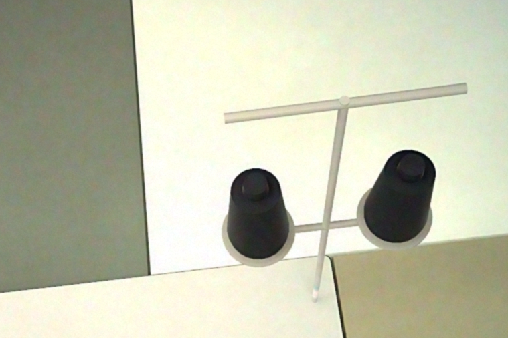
Q1. The thread cone at [408, 195]: how wide? Tell me briefly.
A1. About 0.056 m.

Q2. Compute the depth of the thread cone at [408, 195] in camera coordinates. Tell me briefly.
A2. Roughly 0.691 m.

